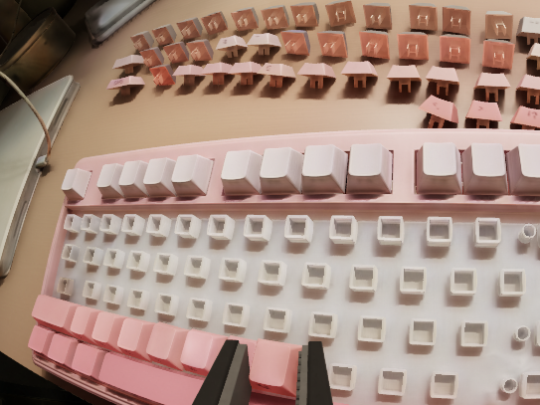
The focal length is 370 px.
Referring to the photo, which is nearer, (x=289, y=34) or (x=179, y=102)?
(x=289, y=34)

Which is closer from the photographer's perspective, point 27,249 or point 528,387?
point 528,387

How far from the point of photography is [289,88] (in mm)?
231

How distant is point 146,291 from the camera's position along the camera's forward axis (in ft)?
0.58

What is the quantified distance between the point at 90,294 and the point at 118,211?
0.05 m

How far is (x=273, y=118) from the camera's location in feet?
0.73

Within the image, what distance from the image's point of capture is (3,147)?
0.35 meters

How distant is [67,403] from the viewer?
0.79 meters

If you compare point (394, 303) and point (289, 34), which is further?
point (289, 34)

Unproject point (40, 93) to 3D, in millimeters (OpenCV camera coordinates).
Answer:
(-268, -128, 367)

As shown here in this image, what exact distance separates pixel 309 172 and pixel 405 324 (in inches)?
2.74

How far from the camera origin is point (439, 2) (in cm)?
22.4

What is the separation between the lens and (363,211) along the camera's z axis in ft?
0.49

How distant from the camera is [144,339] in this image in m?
0.15

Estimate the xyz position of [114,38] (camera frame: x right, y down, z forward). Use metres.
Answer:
(-0.184, -0.190, 0.384)

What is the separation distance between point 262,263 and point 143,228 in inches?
3.07

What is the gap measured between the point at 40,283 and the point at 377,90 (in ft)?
0.89

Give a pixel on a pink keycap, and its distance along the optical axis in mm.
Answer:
[477, 111], 157 mm
